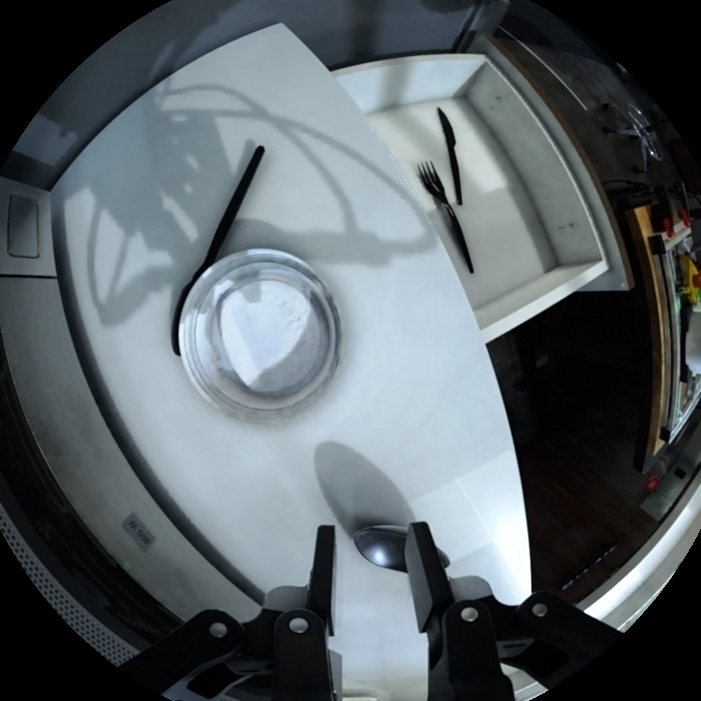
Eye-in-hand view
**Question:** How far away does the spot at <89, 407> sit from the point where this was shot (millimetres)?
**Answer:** Approximately 124 mm.

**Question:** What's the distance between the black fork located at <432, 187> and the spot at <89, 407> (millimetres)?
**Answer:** approx 398 mm

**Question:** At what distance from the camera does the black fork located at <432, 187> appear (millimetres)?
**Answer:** Around 276 mm.

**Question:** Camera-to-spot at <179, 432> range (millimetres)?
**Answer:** Roughly 161 mm.

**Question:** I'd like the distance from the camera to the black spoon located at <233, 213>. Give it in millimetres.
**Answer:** 135 mm, roughly.

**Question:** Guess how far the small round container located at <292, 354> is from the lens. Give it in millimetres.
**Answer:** Maybe 151 mm.

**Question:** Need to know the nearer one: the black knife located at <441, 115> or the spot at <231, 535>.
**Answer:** The spot at <231, 535> is closer.

